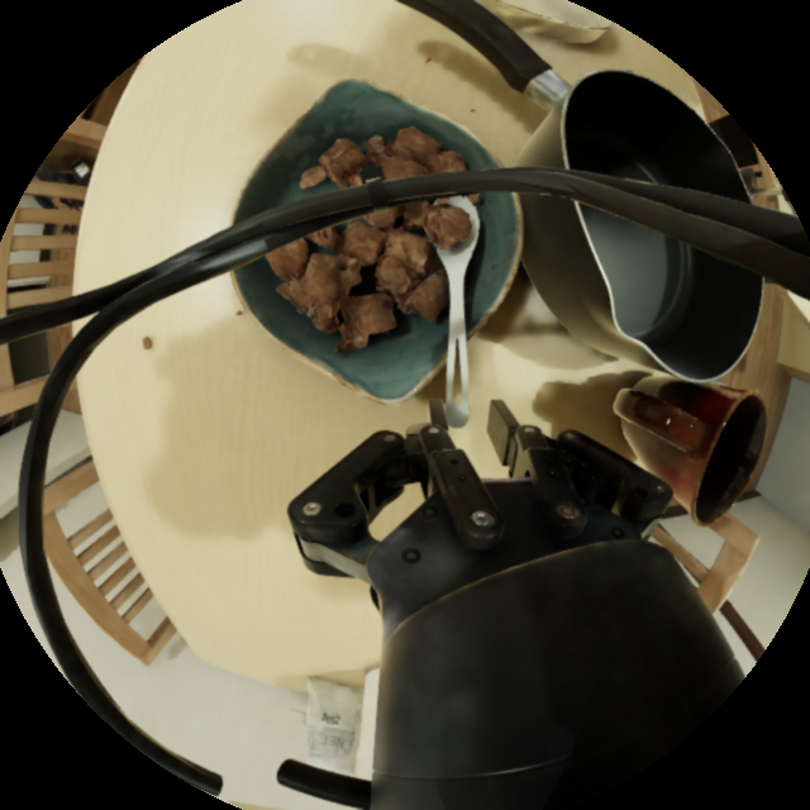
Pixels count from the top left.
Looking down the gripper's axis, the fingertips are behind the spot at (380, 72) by 7.2 centimeters.
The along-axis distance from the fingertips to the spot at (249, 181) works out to 2.5 centimeters.
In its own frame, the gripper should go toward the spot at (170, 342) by 23.9 centimeters left and 4.3 centimeters up.
